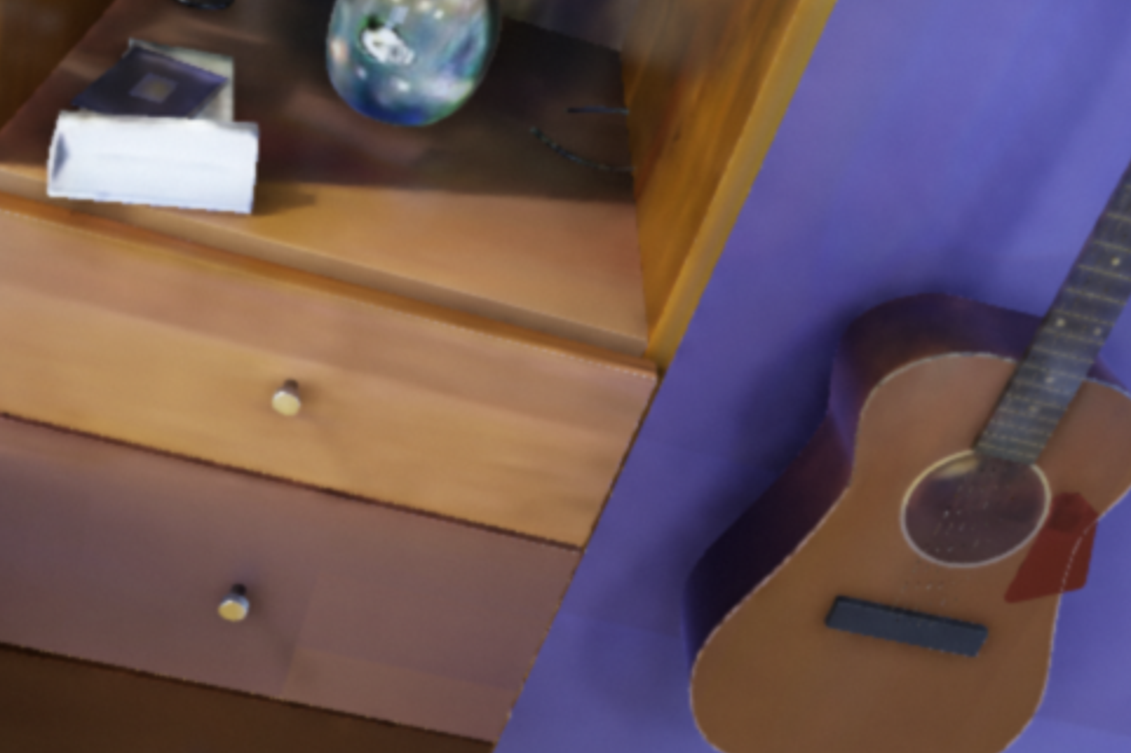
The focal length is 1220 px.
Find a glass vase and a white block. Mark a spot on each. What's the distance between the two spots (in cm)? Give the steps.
Glass vase: at (397, 55), depth ≈ 68.1 cm
White block: at (137, 155), depth ≈ 57.8 cm
Gap in the image plane ≈ 12.5 cm
Depth gap = 68.1 − 57.8 = 10.3 cm
Distance = √(gap in the image plane² + depth gap²) = √(12.5² + 10.3²) = 16.2 cm
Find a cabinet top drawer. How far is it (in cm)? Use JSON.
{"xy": [224, 317], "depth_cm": 59.5}
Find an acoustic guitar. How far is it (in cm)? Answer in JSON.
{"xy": [935, 470], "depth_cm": 101.9}
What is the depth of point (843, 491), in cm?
102.7
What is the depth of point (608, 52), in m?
0.94
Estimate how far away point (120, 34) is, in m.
0.72
